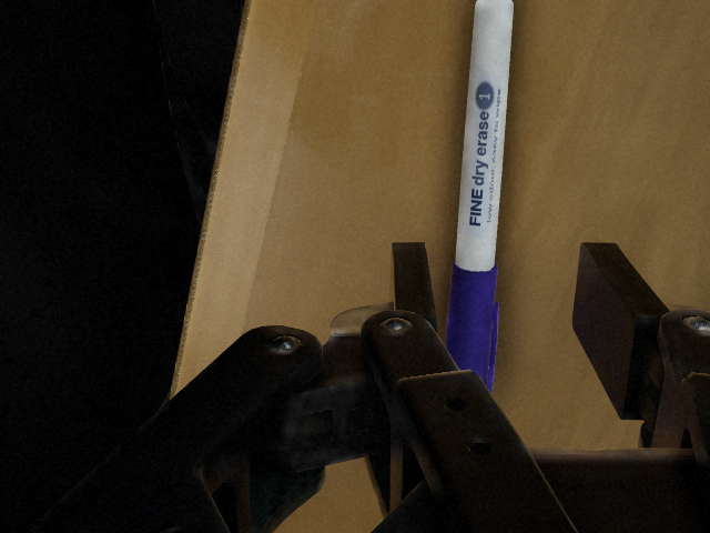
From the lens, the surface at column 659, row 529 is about 9 cm away.
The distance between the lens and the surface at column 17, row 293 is 33 cm.
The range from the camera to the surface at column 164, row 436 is 10 cm.
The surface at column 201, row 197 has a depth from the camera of 108 cm.
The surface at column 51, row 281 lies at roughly 35 cm from the camera.
